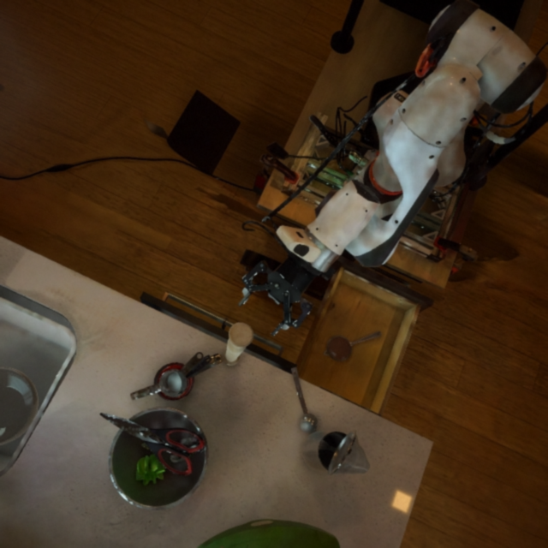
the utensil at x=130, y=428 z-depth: 1.094m
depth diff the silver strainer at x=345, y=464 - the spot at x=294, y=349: -1.213m
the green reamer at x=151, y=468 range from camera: 1.112m
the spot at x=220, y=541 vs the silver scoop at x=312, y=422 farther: the silver scoop at x=312, y=422
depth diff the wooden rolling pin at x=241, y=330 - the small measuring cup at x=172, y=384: -0.194m
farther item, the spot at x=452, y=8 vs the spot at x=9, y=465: the spot at x=9, y=465
